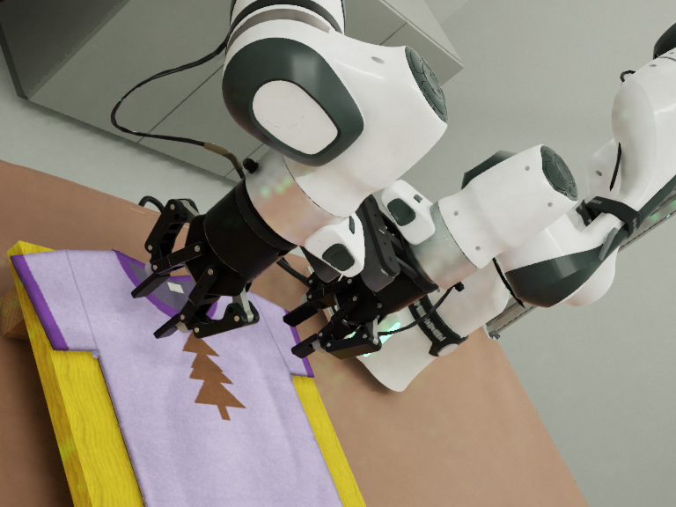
Operator: What's the straight distance from the point at (585, 270) over to the point at (129, 119)? In millimetres, please.
Robot: 1976 mm
Operator: What's the straight distance from the point at (219, 33) over to the point at (82, 220)? In millimetres, please.
Robot: 1575 mm
Operator: What's the straight distance from the point at (59, 400) over to the point at (356, 271)? In millimetres, please.
Robot: 285 mm
